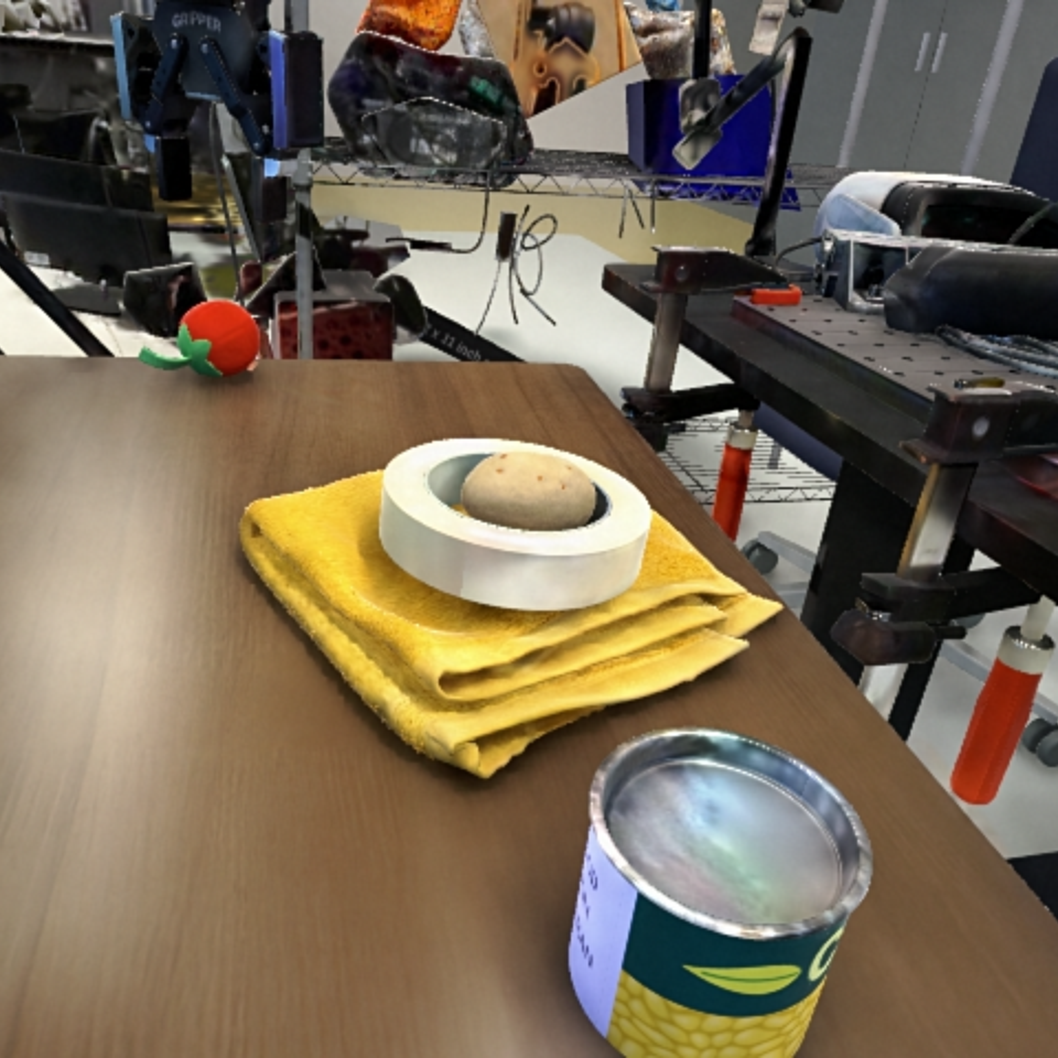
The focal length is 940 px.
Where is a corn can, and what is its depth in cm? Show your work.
Position in the image: (719, 827)
Opposite edges: (582, 881), (848, 915)
Span in pixels = sqrt((848 - 582)^2 + (915 - 881)^2) = 268 px
Physical span ≈ 6.1 cm
Distance = focal length * physical span / span in pixels = 940 * 6.1 / 268 = 21.4 cm
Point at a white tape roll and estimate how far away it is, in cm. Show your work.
Position in the image: (461, 552)
Opposite edges: (381, 498), (643, 550)
Span in pixels = sqrt((643 - 381)^2 + (550 - 498)^2) = 267 px
Physical span ≈ 10.5 cm
Distance = focal length * physical span / span in pixels = 940 * 10.5 / 267 = 37.0 cm
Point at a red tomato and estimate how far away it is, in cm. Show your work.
Position in the image: (228, 325)
Opposite edges: (198, 304), (198, 374)
Span in pixels = 374 - 304 = 70 px
Physical span ≈ 4.5 cm
Distance = focal length * physical span / span in pixels = 940 * 4.5 / 70 = 60.4 cm
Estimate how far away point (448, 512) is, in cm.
36.2
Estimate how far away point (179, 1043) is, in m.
0.221
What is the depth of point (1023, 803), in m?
1.359
